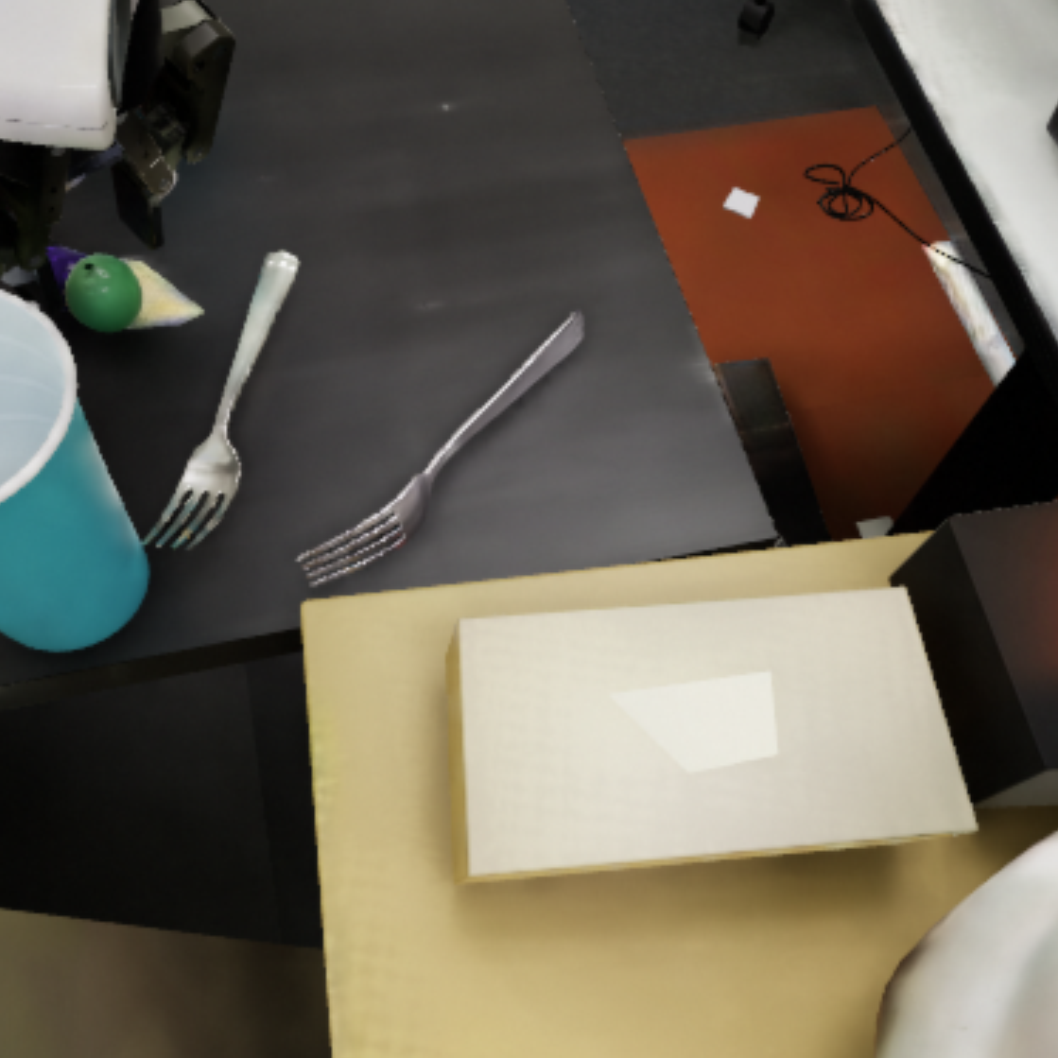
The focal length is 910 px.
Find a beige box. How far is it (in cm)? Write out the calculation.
Position in the image: (841, 719)
Edge pixels: (448, 751), (941, 706)
Size in pixels = sqrt((941 - 448)^2 + (751 - 706)^2) = 495 px
Real size: about 16.2 cm
Depth = focal length * real size / size in pixels = 910 * 16.2 / 495 = 29.8 cm
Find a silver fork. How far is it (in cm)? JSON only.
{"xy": [214, 469], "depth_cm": 40.5}
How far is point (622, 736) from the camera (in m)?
0.29
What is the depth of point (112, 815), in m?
1.08
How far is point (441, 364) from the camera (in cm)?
43.7
